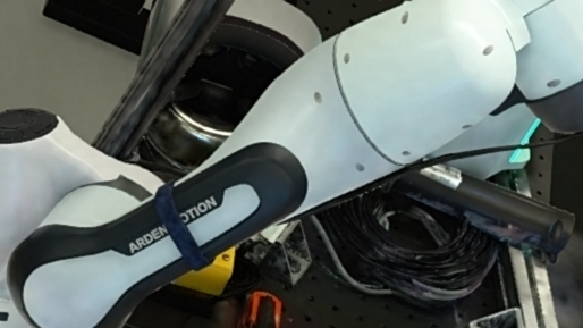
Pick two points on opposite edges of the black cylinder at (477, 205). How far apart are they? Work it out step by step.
True size ≈ 4.7 cm
Endpoints: (468, 226), (488, 181)
Size in the image = √((488 - 468)² + (226 - 181)²) = 49 px
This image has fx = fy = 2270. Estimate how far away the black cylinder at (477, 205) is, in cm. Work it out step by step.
Depth = focal length · true size / size in the image = 2270 · 4.7 / 49 = 217.7 cm
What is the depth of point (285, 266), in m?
2.077
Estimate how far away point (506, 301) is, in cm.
219.0
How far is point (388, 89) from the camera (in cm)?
163.6
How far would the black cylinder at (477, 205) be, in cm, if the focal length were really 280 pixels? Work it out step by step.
Depth = focal length · true size / size in the image = 280 · 4.7 / 49 = 26.9 cm
